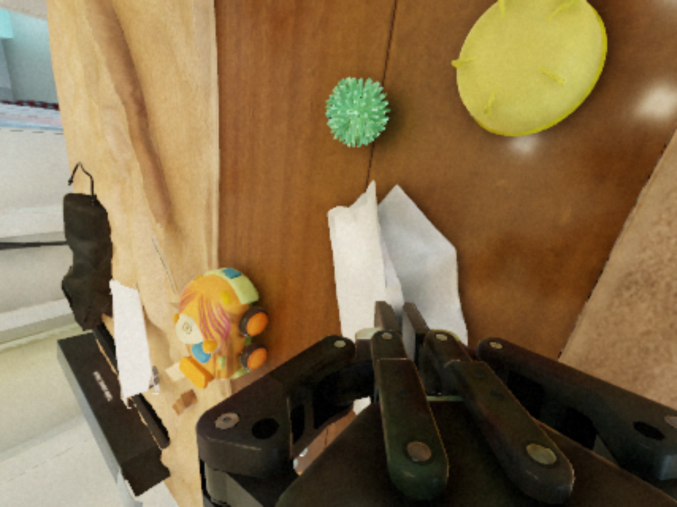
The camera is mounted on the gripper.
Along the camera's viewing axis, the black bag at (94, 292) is 58.8 centimeters out.
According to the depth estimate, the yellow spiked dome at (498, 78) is 13.0 centimeters from the camera.
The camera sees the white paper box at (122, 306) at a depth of 48.3 centimeters.
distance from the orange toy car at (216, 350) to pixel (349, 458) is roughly 28.2 centimeters
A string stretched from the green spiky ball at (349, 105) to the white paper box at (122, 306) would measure 48.0 centimeters.
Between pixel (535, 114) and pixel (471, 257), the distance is 8.1 centimeters.
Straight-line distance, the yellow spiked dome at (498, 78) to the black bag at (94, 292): 70.6 centimeters.
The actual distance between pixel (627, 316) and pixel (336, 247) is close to 16.9 centimeters.
